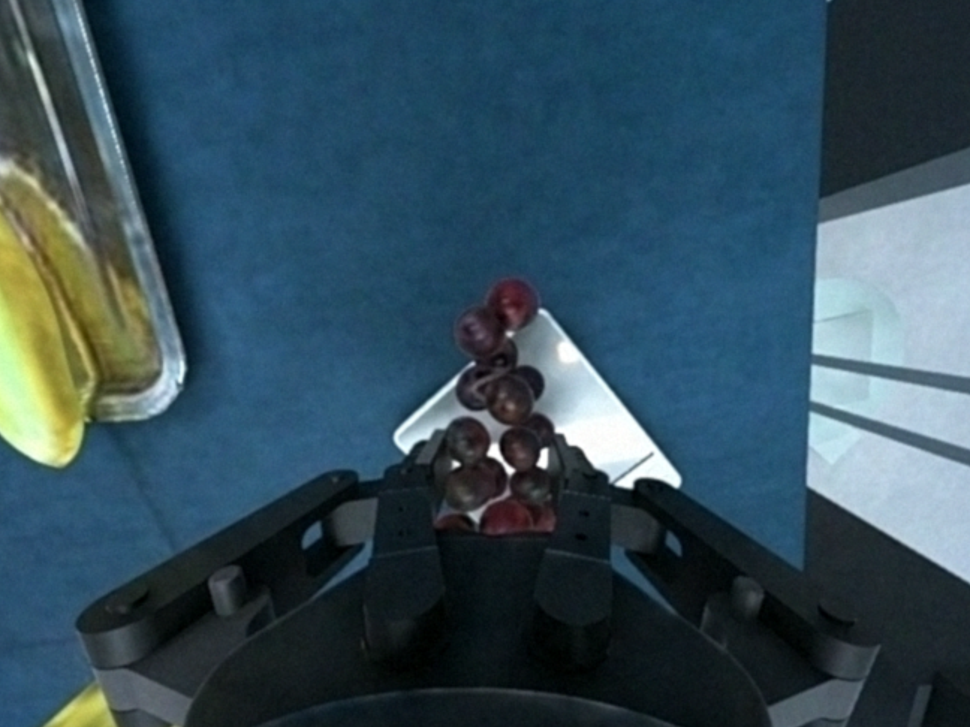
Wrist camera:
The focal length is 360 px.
gripper-frame up/down to the yellow banana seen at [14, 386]	0.027m up
the yellow banana lateral offset from the gripper axis	0.211m to the left
end effector approach distance the yellow banana	0.015m
